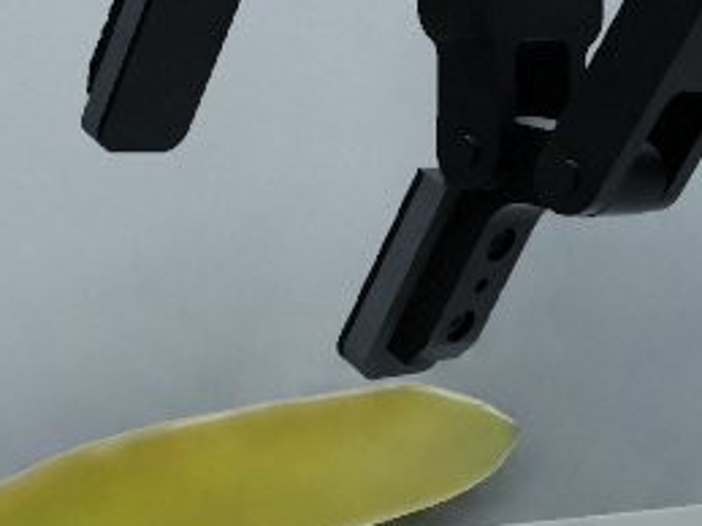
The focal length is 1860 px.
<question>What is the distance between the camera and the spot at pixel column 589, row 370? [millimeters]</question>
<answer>503 millimeters</answer>
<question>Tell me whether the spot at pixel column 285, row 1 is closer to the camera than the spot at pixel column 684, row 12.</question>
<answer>no</answer>
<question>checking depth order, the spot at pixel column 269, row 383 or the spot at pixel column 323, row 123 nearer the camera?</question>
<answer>the spot at pixel column 269, row 383</answer>
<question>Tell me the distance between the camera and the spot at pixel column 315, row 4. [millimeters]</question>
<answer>658 millimeters</answer>
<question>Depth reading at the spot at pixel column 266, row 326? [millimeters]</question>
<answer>518 millimeters</answer>
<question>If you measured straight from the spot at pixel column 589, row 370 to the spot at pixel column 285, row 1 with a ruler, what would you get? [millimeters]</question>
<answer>217 millimeters</answer>
